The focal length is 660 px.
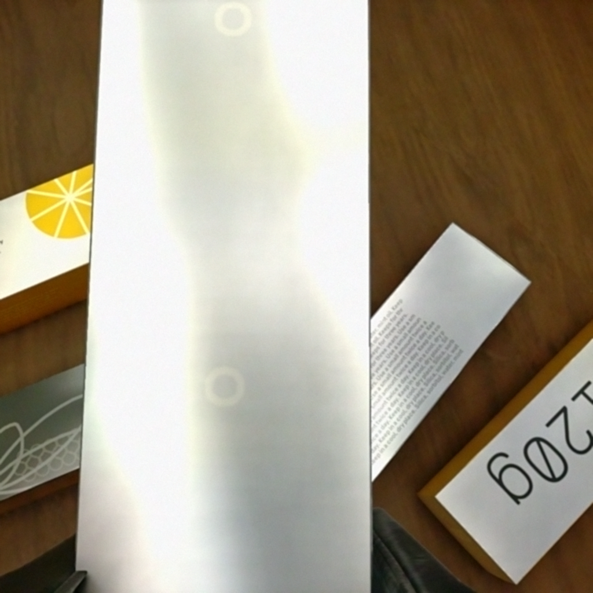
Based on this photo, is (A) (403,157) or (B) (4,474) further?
(A) (403,157)

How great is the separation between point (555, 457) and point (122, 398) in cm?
22.3

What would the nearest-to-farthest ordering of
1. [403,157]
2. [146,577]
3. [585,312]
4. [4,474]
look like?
[146,577] < [4,474] < [585,312] < [403,157]

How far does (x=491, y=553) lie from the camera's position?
24.9 centimetres

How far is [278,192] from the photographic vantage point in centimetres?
8.4

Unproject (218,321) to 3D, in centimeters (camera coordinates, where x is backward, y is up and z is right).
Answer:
(-8.2, -0.3, -1.0)

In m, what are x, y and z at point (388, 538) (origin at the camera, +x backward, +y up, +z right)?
(-0.092, -0.034, 0.013)

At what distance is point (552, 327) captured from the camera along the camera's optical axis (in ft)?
1.032

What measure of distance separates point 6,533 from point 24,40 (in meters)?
0.251

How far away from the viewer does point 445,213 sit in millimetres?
330

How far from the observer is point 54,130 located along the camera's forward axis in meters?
0.339

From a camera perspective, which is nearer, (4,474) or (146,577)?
(146,577)

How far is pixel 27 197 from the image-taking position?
287mm

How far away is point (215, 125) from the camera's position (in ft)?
0.278

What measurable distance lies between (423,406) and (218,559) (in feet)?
0.651

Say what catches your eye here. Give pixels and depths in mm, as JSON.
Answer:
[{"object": "silver toothpaste box", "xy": [438, 325], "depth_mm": 276}]

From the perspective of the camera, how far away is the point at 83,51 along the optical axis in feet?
1.155
